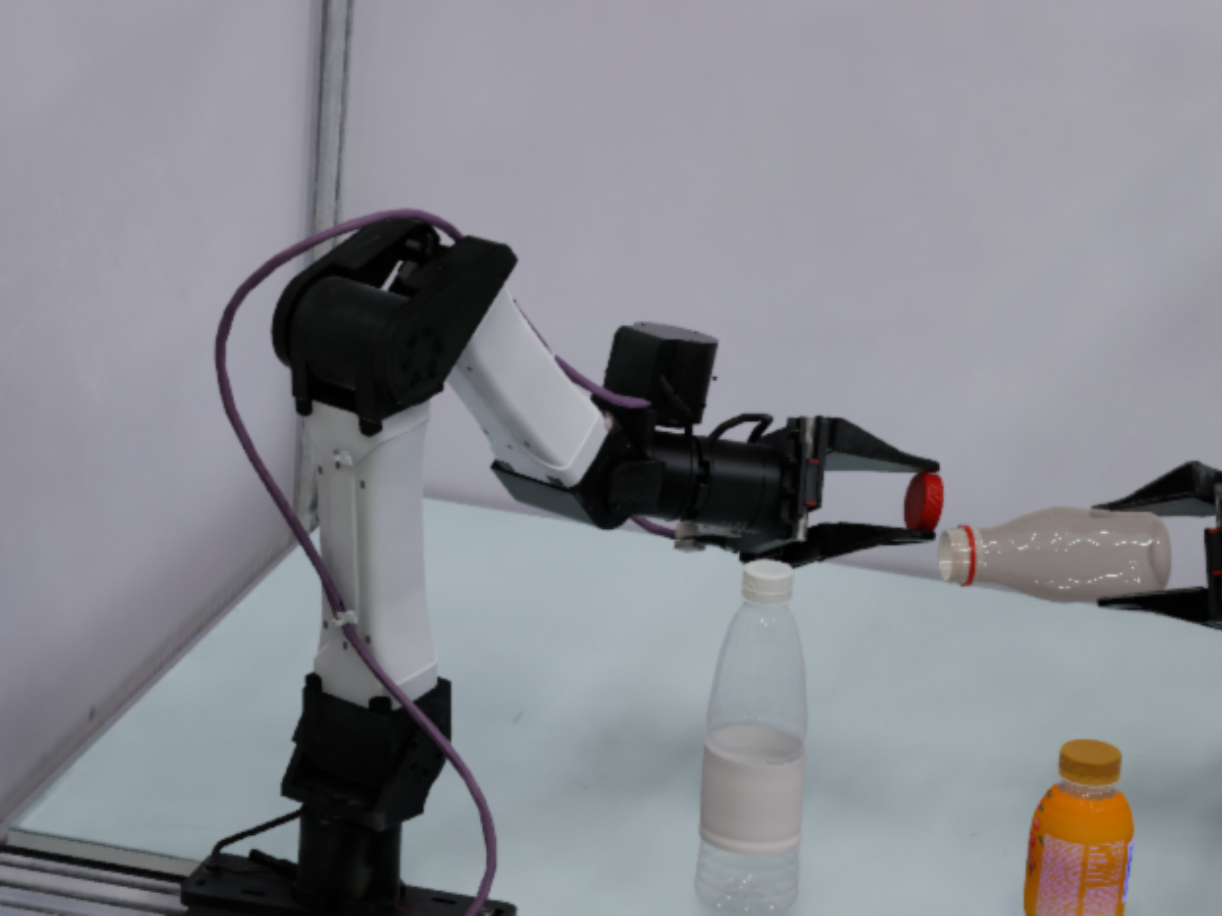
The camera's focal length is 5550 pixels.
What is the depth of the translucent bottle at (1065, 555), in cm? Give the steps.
Real size ≈ 15.2 cm
Edges: (937, 555), (1171, 555)
Size in pixels = 1171 − 937 = 234 px
Distance from the camera = focal length × real size / size in pixels = 5550 × 15.2 / 234 = 360.5 cm
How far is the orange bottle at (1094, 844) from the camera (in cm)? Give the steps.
Real size ≈ 6.6 cm
Edges: (1027, 840), (1131, 847)
Size in pixels = √((1131 − 1027)² + (847 − 840)²) = 104 px
Distance from the camera = focal length × real size / size in pixels = 5550 × 6.6 / 104 = 352.2 cm
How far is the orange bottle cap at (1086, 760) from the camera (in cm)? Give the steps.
Real size ≈ 3.9 cm
Edges: (1059, 760), (1121, 760)
Size in pixels = 1121 − 1059 = 62 px
Distance from the camera = focal length × real size / size in pixels = 5550 × 3.9 / 62 = 349.1 cm
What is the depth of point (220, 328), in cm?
328.7
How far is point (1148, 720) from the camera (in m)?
3.881
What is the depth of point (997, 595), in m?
4.098
